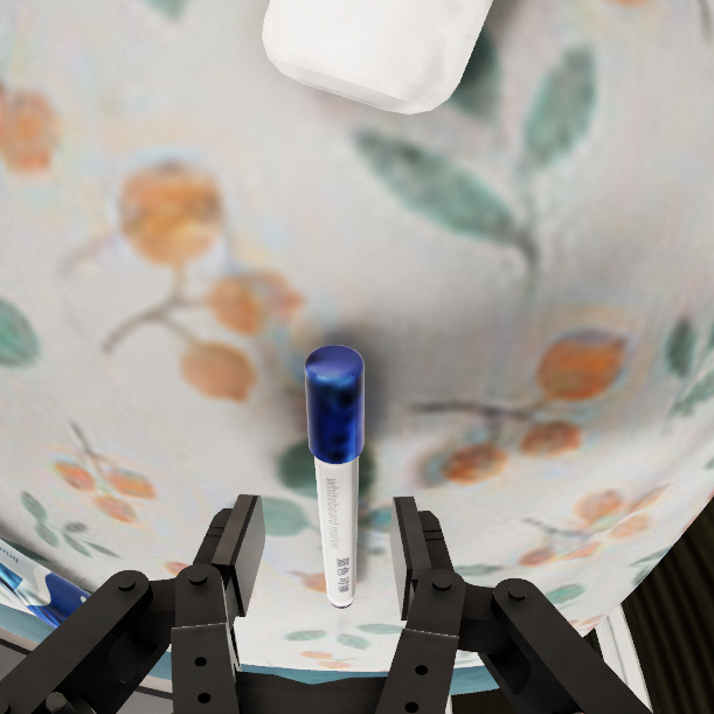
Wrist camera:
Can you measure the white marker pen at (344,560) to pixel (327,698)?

Looks like 9.4 cm.

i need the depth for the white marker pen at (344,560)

Maybe 16.3 cm.

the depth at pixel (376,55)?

I'd estimate 5.8 cm.

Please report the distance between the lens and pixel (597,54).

It's 7.6 cm away.

